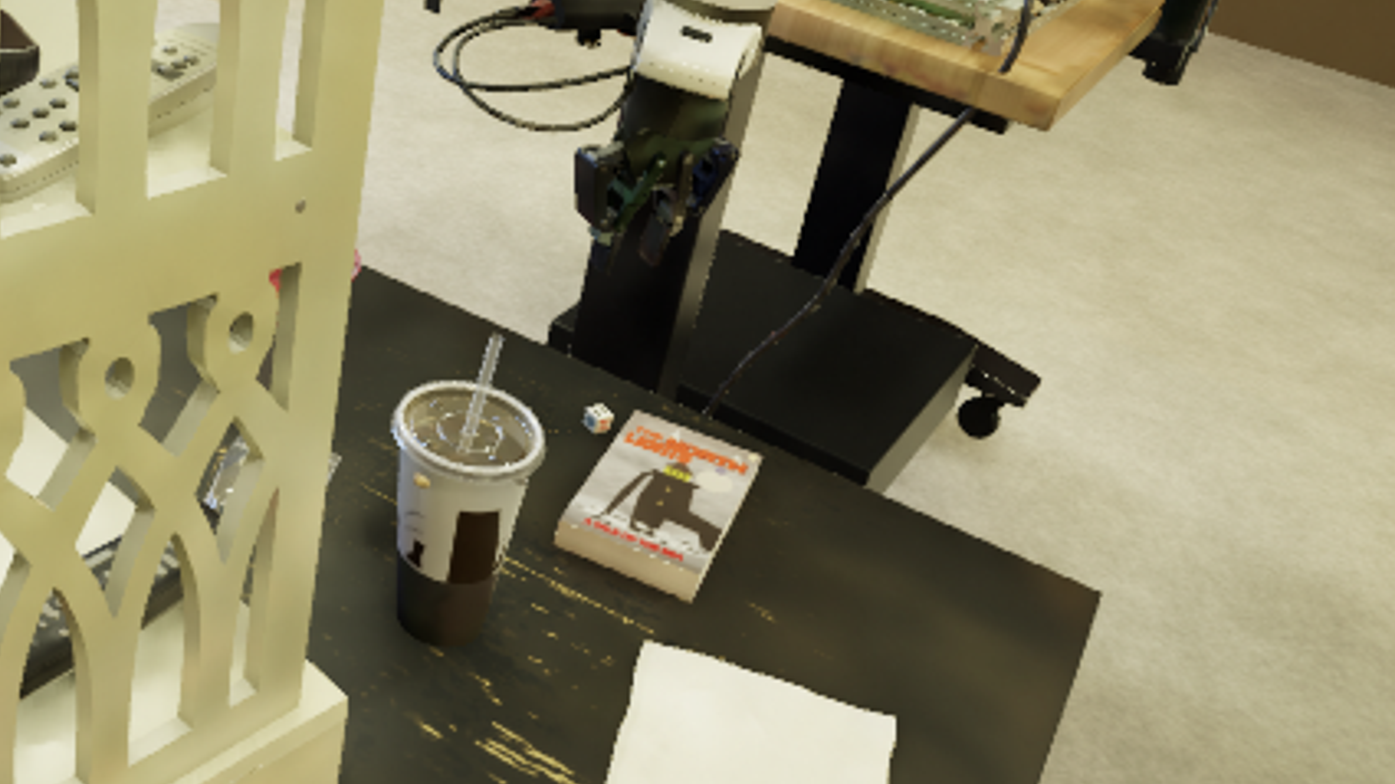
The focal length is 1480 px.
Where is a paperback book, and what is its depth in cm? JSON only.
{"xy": [664, 500], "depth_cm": 108.2}
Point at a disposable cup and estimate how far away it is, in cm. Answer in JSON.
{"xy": [461, 569], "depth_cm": 90.9}
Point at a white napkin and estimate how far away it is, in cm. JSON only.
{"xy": [772, 749], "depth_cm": 92.2}
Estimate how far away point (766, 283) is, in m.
1.934
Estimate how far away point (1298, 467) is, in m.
2.081
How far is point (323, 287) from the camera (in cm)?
62.3
